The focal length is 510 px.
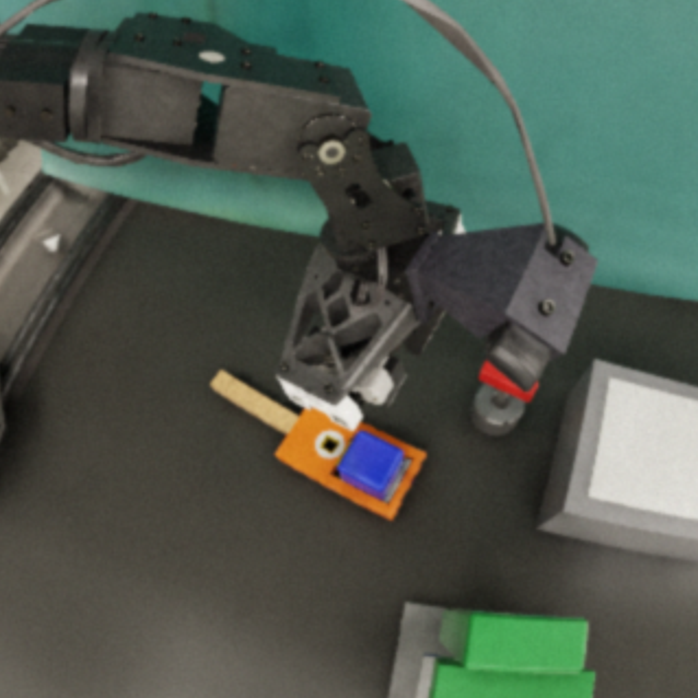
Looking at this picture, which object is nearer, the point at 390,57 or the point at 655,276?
the point at 390,57

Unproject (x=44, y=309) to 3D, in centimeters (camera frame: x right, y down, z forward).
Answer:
(-35.2, -2.7, 51.7)

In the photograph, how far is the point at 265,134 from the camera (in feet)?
0.59

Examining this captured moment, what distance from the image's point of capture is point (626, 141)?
0.37 metres

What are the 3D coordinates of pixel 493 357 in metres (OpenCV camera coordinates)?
(0.058, 0.004, 0.200)

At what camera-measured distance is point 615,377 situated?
36.4cm

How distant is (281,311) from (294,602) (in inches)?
11.00

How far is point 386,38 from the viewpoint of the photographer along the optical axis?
35.5 cm

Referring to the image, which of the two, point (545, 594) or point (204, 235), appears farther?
point (204, 235)

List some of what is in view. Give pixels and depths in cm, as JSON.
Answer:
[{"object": "grey box", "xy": [569, 480], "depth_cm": 33.2}, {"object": "blue block", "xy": [379, 458], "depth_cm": 39.4}]

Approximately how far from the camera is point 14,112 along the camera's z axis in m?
0.15

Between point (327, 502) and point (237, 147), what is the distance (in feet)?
1.04

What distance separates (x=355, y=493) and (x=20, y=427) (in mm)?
359

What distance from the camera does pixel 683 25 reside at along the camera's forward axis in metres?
0.26

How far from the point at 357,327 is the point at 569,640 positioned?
7.68 inches

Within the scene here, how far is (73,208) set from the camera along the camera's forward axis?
2.026ft

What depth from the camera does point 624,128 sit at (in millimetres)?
356

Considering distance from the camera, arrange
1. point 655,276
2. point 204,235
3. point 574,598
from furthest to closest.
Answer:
point 204,235 > point 655,276 > point 574,598
